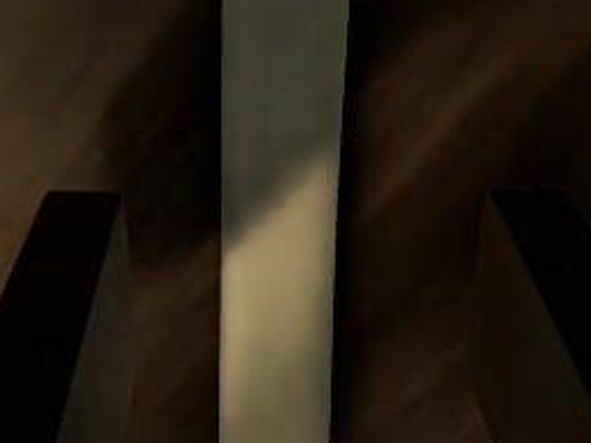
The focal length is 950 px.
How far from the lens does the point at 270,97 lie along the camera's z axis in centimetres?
8.6

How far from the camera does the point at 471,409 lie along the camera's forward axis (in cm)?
11.9

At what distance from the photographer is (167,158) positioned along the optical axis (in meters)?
0.096

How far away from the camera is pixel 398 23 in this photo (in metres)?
0.088

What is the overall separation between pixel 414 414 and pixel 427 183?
0.034 metres

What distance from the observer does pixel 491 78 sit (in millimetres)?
92

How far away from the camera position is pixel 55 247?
0.077m

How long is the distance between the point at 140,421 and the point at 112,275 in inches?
1.67

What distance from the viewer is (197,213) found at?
100 mm

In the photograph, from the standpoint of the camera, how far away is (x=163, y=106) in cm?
9.2

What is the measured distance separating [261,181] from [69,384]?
0.034 metres

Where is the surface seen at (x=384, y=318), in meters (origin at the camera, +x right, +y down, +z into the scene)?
(0.010, 0.011, 0.110)

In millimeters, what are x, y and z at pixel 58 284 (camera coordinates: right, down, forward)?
(-18, 5, 72)

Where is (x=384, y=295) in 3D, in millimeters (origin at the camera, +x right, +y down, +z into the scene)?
(10, 8, 108)

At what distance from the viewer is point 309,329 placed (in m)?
0.099
